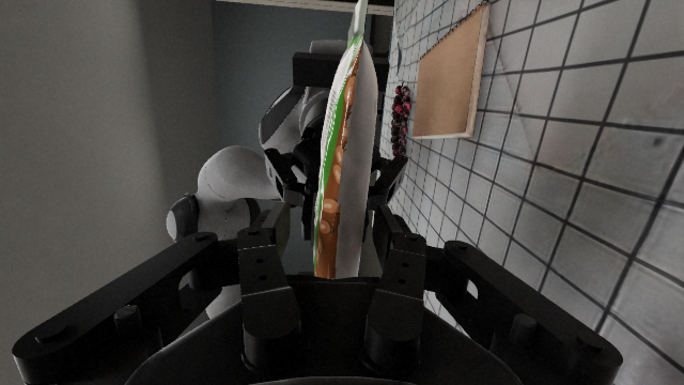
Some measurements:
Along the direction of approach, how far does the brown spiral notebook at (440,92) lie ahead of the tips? 29.6 centimetres
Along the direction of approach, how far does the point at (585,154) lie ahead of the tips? 4.6 centimetres
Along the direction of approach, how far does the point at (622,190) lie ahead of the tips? 1.4 centimetres
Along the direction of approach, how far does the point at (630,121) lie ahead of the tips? 2.5 centimetres
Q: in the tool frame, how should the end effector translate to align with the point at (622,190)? Right: 17.8 centimetres, up: 1.2 centimetres
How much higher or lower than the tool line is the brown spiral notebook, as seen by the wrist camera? Up: 7.8 centimetres
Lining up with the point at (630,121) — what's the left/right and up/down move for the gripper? Right: 18.0 centimetres, up: 5.3 centimetres
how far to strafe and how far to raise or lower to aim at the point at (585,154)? Right: 17.8 centimetres, up: 2.9 centimetres
